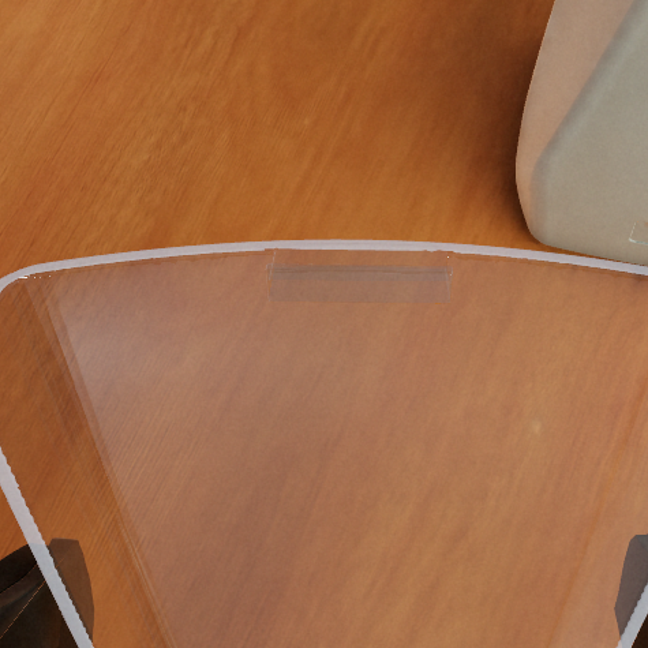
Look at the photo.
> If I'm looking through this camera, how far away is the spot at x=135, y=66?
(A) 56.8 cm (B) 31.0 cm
(B) 31.0 cm
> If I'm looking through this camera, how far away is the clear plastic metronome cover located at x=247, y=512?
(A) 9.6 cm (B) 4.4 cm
(A) 9.6 cm
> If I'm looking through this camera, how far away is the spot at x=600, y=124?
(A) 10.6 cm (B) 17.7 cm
(B) 17.7 cm
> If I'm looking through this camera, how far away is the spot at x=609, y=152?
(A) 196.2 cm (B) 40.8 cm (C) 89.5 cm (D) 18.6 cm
(D) 18.6 cm
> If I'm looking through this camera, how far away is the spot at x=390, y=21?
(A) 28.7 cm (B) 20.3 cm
(A) 28.7 cm
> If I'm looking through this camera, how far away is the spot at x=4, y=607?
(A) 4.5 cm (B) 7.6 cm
(B) 7.6 cm
